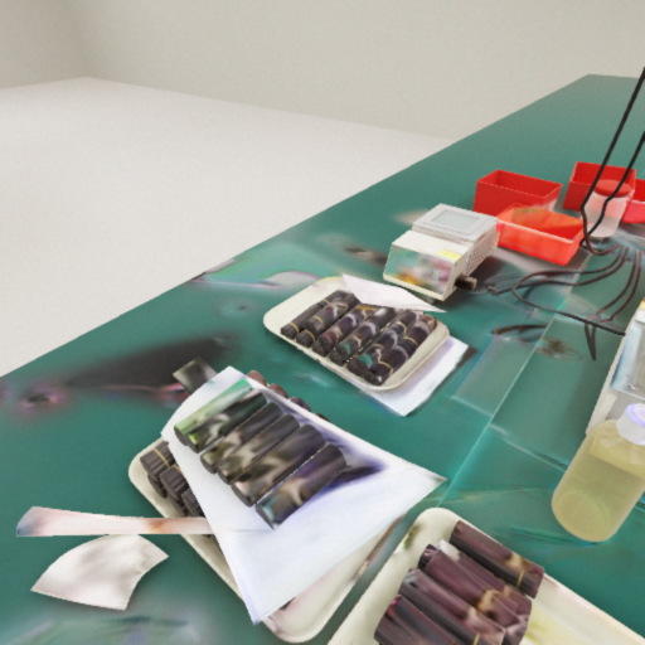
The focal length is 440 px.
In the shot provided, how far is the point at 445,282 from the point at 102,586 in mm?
687

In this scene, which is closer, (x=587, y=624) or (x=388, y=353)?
(x=587, y=624)

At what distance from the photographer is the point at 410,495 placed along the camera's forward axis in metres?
0.465

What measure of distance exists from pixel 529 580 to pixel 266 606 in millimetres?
265

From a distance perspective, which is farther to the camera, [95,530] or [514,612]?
[95,530]

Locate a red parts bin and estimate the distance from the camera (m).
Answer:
(543,241), 0.989 m

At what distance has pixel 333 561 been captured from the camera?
0.407m

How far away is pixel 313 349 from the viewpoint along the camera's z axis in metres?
0.743

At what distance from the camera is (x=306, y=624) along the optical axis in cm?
43.7

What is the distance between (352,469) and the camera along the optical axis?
493 mm

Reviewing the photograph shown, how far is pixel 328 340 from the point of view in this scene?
0.713 meters

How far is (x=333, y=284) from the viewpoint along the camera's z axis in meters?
0.916

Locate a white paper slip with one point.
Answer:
(107, 575)

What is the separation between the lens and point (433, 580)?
1.382 ft

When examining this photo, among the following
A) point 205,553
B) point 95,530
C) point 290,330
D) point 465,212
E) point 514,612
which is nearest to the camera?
point 514,612

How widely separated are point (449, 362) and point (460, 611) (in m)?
0.407

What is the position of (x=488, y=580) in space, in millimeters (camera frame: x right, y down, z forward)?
(165, 257, 441)

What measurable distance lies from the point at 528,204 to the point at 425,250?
16.84 inches

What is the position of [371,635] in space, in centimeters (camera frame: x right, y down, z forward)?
(4.8, 31.2, 44.0)

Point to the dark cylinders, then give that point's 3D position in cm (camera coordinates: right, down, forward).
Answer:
(295, 446), at (-3.0, 13.7, 48.8)
